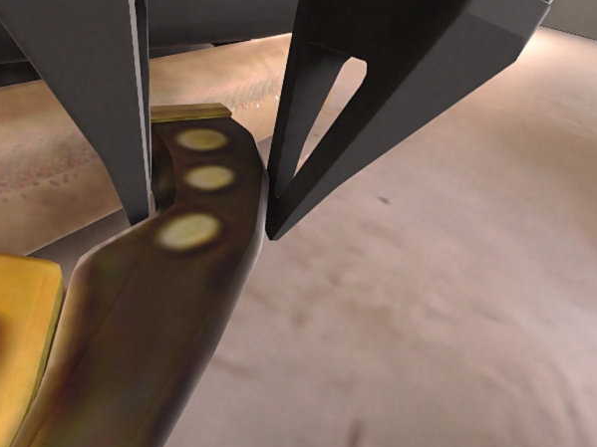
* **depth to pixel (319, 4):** 8.1 cm
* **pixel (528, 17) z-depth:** 5.0 cm
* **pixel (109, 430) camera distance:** 3.8 cm
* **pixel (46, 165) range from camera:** 10.9 cm
